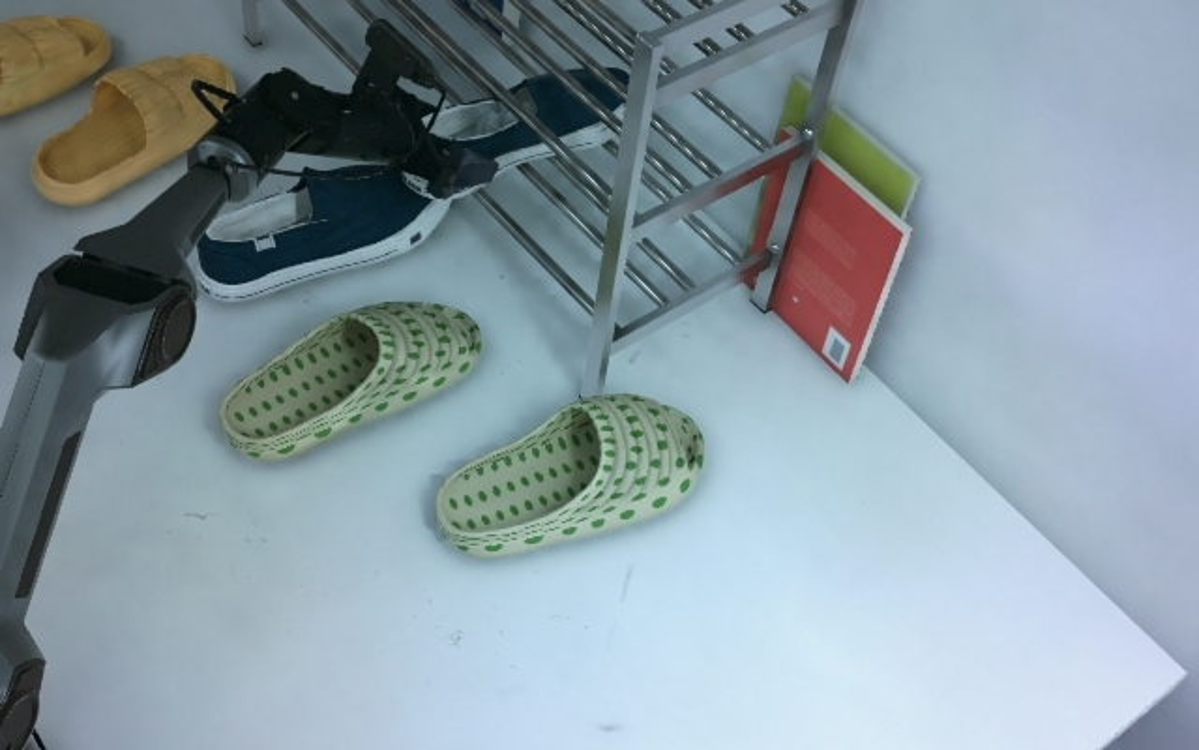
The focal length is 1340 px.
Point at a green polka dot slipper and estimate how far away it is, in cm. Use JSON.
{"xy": [274, 419], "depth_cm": 118.1}
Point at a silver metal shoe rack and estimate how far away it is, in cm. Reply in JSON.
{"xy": [604, 330], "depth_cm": 115.4}
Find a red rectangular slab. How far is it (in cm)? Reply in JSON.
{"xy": [857, 278], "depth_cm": 121.0}
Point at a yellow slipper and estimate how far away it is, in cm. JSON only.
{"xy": [49, 57], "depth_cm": 142.6}
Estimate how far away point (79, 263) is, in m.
0.943
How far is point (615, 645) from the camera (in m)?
1.088
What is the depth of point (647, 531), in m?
1.162
